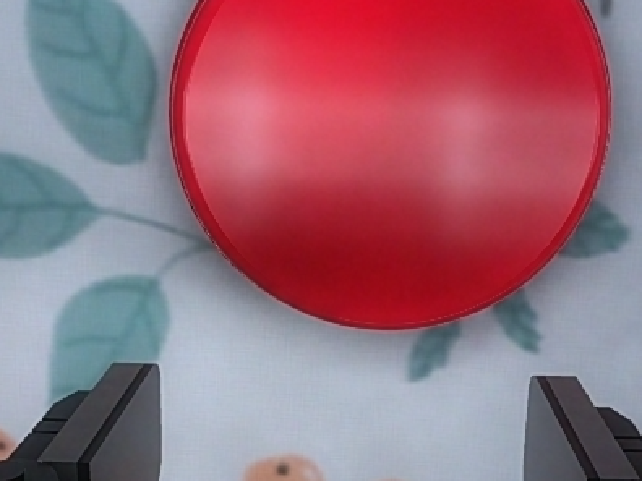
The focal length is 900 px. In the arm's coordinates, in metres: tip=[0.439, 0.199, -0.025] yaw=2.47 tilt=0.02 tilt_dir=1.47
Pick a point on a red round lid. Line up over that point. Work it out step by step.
Red round lid: at (313, 88)
Spot straight below the gripper: (346, 319)
Error right in the image ~ -0.008 m
Error up in the image ~ 0.051 m
Image right, in the arm's axes = (cos(yaw), sin(yaw)) = (cos(2.47), sin(2.47)) = (-0.783, 0.622)
Image up, in the arm's axes = (-sin(yaw), cos(yaw)) = (-0.622, -0.783)
Move = error right * image right + error up * image up = -0.008 * (-0.783, 0.622) + 0.051 * (-0.622, -0.783) = (-0.025, -0.045) m
New position = tip + move = (0.439, 0.199) + (-0.025, -0.045) = (0.414, 0.154) m
Distance to move = sqrt((-0.025)**2 + (-0.045)**2) = 0.051 m
Lined up to begin with (within 0.02 m)? 0.051 >= 0.02, so no
